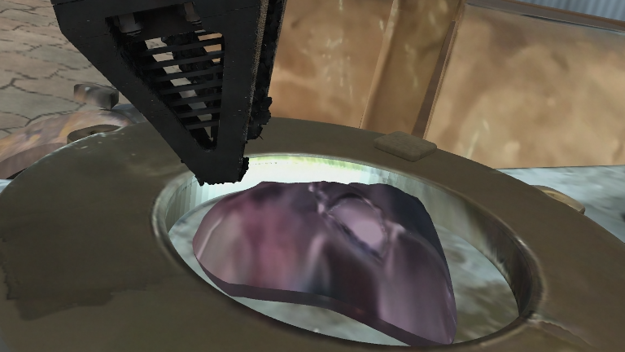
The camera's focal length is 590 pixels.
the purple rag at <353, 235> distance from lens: 11.5 inches
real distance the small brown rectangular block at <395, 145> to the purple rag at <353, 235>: 4.9 inches
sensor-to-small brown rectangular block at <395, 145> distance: 15.8 inches
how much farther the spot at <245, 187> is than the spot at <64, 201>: 3.8 inches
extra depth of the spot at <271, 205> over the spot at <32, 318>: 4.3 inches
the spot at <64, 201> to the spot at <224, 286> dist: 3.2 inches
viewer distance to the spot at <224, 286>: 10.3 inches
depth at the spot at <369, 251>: 11.2 inches
